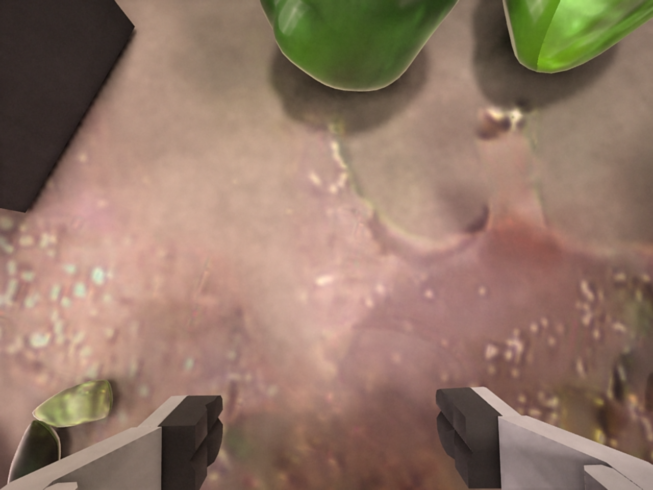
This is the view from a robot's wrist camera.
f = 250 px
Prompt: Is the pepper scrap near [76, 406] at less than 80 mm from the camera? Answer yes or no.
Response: No

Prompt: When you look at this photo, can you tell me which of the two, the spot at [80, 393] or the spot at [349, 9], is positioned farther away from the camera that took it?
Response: The spot at [80, 393]

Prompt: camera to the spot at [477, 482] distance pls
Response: Approx. 64 mm

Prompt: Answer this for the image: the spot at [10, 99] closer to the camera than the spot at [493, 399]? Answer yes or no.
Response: No

